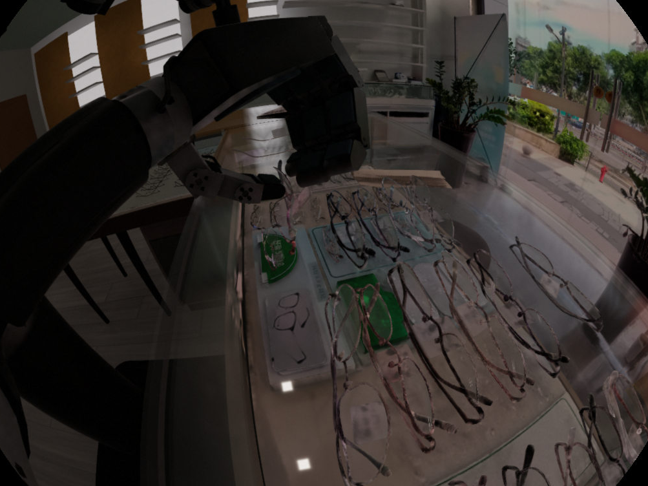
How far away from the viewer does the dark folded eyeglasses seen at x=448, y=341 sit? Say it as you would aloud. One hundred forty-two millimetres.
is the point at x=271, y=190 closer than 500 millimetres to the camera Yes.
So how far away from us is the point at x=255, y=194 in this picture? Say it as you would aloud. Two hundred thirty millimetres.
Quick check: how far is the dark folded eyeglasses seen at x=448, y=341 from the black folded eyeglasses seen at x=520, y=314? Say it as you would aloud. Seventy-four millimetres.
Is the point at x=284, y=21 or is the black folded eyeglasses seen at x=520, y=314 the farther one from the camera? The black folded eyeglasses seen at x=520, y=314.
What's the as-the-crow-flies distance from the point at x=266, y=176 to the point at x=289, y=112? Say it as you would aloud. Seventy-nine millimetres.
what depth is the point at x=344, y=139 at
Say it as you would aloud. Two hundred eight millimetres.
